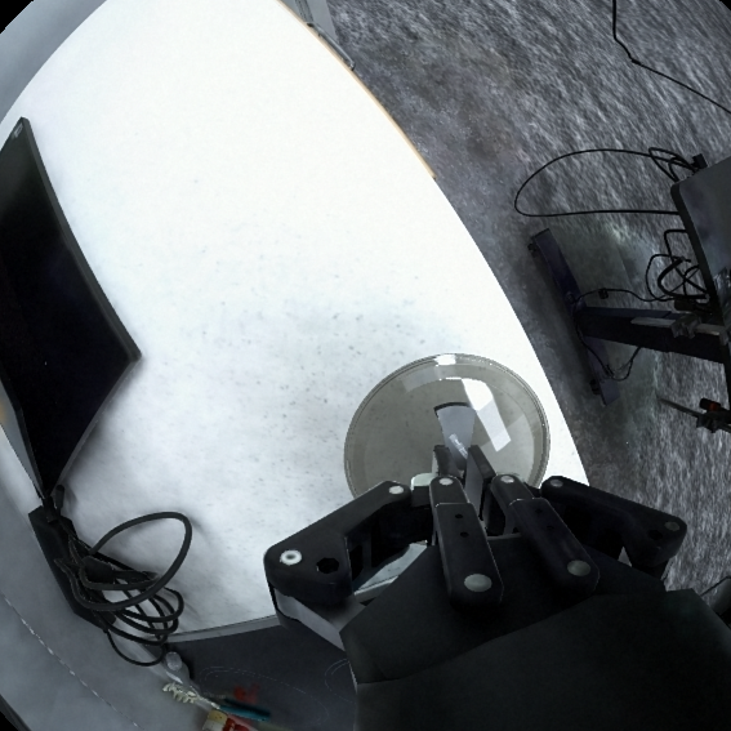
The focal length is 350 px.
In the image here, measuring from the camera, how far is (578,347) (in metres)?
1.028

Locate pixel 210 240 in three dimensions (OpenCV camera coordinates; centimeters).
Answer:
(-10.1, -8.1, 20.2)

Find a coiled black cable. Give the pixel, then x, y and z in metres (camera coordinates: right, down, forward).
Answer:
(102, 575), at (-0.239, 0.186, 0.210)

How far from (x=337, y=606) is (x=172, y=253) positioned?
229 millimetres

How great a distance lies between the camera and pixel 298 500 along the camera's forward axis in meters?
0.227

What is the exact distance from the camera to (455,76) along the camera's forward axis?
0.903 metres

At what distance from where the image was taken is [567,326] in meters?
1.021

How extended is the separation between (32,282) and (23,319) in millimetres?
36

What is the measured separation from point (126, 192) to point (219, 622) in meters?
0.395

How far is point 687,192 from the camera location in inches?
10.54

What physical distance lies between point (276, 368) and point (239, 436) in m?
0.056

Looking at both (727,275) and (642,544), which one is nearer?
(642,544)

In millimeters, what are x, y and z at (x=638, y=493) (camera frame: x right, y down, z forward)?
(1159, 539, 1092)

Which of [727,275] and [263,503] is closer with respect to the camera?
[263,503]

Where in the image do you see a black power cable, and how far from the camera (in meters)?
(163, 583), 0.176 meters

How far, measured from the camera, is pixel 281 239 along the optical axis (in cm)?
19.9

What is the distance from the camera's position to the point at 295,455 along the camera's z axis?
22.1 cm

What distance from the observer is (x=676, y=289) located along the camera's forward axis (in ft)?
3.084

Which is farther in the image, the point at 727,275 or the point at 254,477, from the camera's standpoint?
the point at 727,275

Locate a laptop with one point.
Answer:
(27,285)
